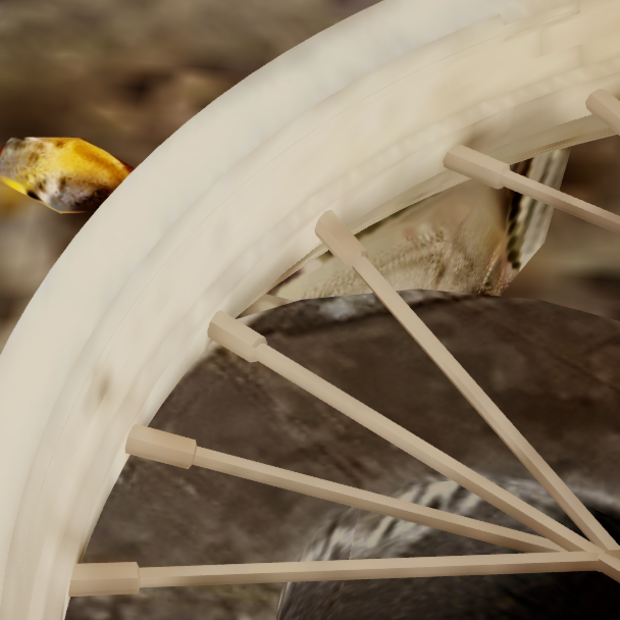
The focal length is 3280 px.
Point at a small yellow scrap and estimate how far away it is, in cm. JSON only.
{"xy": [46, 165], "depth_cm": 81.4}
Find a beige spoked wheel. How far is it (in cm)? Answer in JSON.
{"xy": [40, 452], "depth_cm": 57.0}
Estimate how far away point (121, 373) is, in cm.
60.5
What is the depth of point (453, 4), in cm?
67.8
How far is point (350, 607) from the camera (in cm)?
67.3
